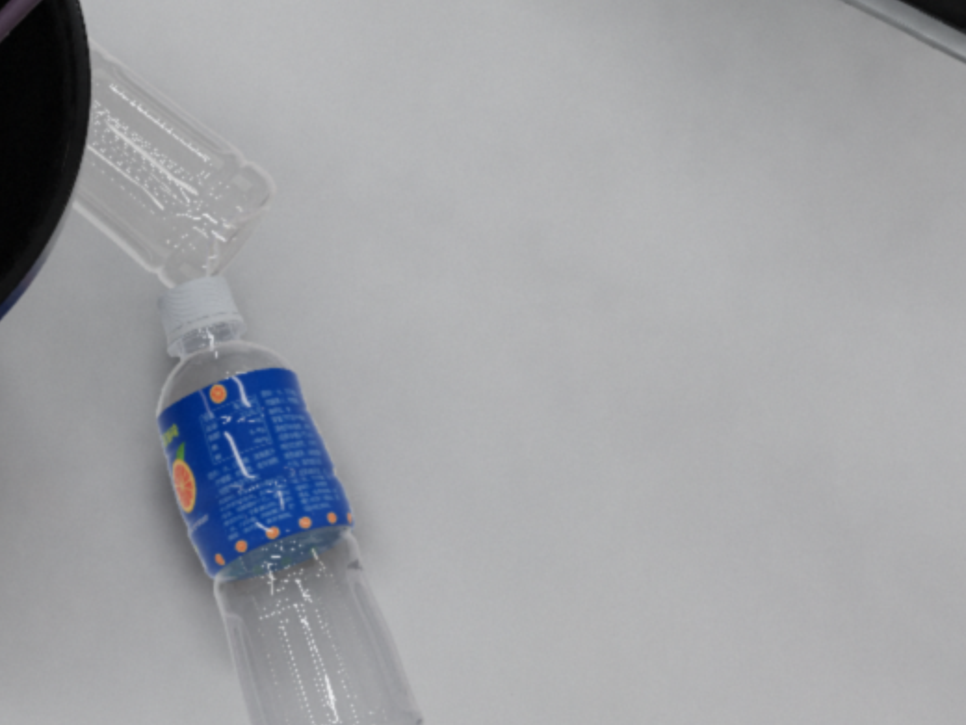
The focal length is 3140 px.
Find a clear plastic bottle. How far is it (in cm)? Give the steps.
Pixel: (288, 619)
Edges: (213, 584), (352, 535)
Span in pixels = sqrt((352 - 213)^2 + (584 - 535)^2) = 147 px
Actual span ≈ 5.7 cm
Depth = focal length * actual span / span in pixels = 3140 * 5.7 / 147 = 121.8 cm
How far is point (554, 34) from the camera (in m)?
1.36
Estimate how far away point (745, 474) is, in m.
1.31
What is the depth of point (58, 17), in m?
1.05
